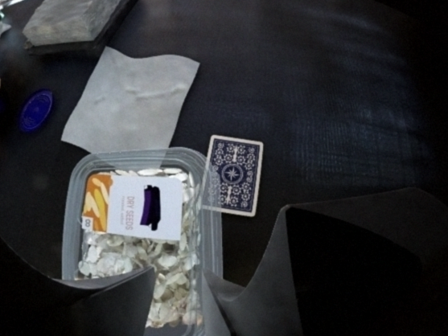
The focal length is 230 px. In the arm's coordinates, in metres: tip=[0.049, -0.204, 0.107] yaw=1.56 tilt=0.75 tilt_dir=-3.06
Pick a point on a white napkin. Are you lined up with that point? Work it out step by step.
White napkin: at (131, 93)
Where the gripper would land, going straight down: (188, 263)
Offset right in the picture ≈ -0.094 m
Offset up in the picture ≈ 0.210 m
Picture right, in the arm's axes = (cos(yaw), sin(yaw)) = (cos(1.56), sin(1.56)) = (0.011, 1.000)
Picture up, in the arm's axes = (-sin(yaw), cos(yaw)) = (-1.000, 0.011)
Move = offset right × picture right + offset up × picture up = -0.094 × (0.011, 1.000) + 0.210 × (-1.000, 0.011) = (-0.211, -0.092) m
New position = tip + move = (0.049, -0.204) + (-0.211, -0.092) = (-0.162, -0.296) m
Distance to move = √((-0.211)² + (-0.092)²) = 0.230 m
Lined up (within 0.02 m)? 0.230 ≥ 0.02, so no
